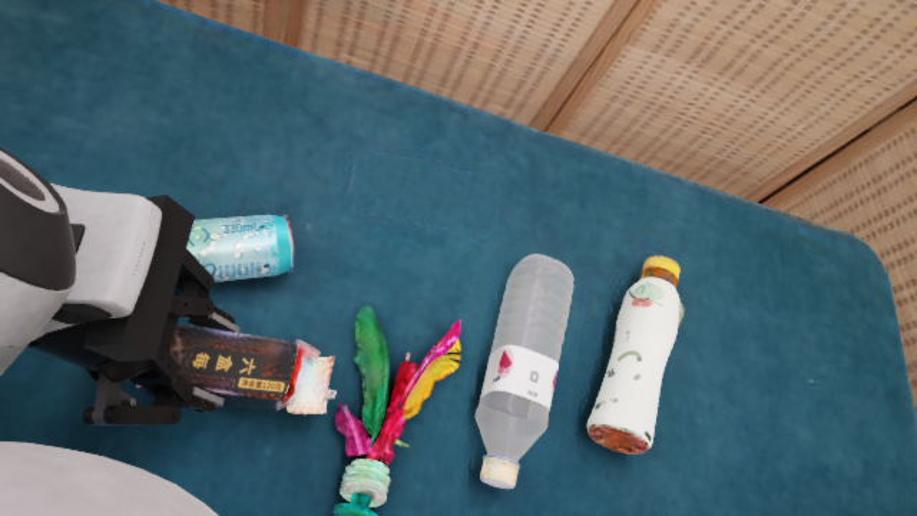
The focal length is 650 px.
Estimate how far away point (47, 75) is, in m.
0.636
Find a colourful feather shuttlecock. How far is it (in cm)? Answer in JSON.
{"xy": [404, 404], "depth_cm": 58.9}
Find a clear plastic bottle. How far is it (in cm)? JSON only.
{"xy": [530, 373], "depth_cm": 59.9}
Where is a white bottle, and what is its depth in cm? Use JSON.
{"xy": [629, 416], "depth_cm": 61.2}
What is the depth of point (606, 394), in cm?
63.6
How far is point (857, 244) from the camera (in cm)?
91.6
